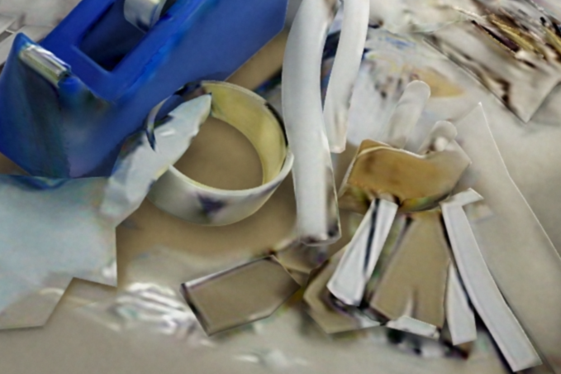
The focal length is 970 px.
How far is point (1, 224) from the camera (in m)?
0.581
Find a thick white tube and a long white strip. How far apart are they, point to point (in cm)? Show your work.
Thick white tube: at (319, 22), depth: about 65.1 cm
Long white strip: at (487, 291), depth: about 60.8 cm
Offset in the image plane: about 20.4 cm
Depth offset = 65.1 - 60.8 = 4.3 cm
Distance = sqrt(offset in the image plane^2 + depth offset^2) = sqrt(20.4^2 + 4.3^2) = 20.8 cm
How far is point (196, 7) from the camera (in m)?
0.597
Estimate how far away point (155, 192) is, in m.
0.611
